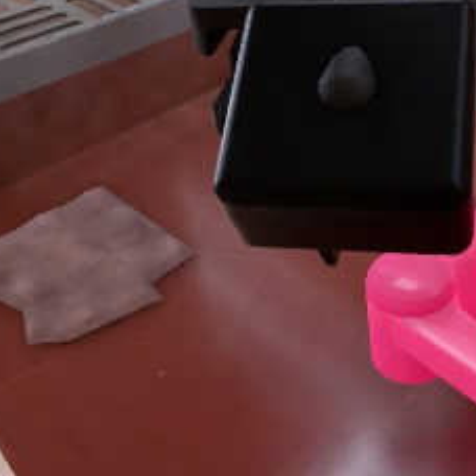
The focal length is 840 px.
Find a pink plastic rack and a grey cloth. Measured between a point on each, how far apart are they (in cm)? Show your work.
Pink plastic rack: pixel (395, 297), depth ≈ 26.9 cm
Grey cloth: pixel (46, 262), depth ≈ 41.1 cm
Offset in the image plane ≈ 15.5 cm
Depth offset = 41.1 − 26.9 = 14.2 cm
Distance = √(offset in the image plane² + depth offset²) = √(15.5² + 14.2²) = 21.0 cm
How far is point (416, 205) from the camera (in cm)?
12.7
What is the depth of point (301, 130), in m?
0.14
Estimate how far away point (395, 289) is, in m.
0.27
